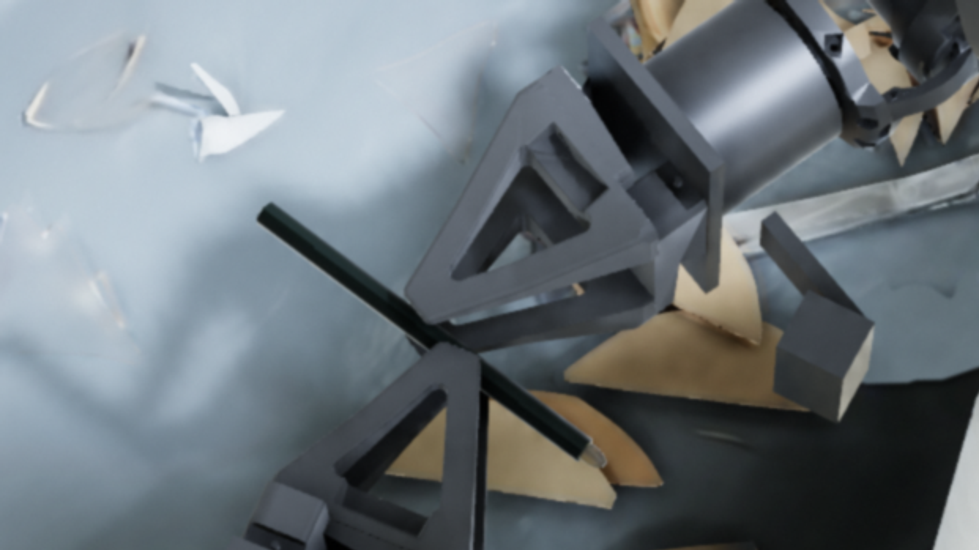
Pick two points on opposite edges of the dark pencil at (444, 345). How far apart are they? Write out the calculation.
Physical size ~ 14.2 cm
Endpoints: (260, 209), (604, 464)
Size in the image = sqrt((604 - 260)**2 + (464 - 209)**2) = 428 px
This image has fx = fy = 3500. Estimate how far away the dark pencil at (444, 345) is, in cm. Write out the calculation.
Distance from the camera = focal length * physical size / size in the image = 3500 * 14.2 / 428 = 116.1 cm
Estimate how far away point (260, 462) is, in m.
1.282
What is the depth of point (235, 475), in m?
1.281
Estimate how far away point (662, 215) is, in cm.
112.0
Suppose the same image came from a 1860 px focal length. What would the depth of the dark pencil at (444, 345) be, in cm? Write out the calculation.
Distance from the camera = focal length * physical size / size in the image = 1860 * 14.2 / 428 = 61.7 cm
